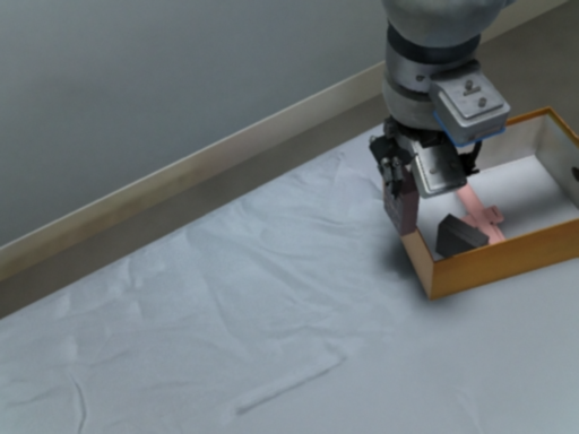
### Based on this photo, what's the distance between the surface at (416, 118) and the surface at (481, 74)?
About 0.07 m

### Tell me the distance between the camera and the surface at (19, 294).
About 1.50 m

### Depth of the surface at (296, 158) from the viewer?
About 1.61 m

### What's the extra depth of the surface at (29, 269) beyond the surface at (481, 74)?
About 1.19 m

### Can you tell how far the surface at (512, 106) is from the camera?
About 1.54 m

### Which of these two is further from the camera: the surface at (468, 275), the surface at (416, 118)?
The surface at (468, 275)

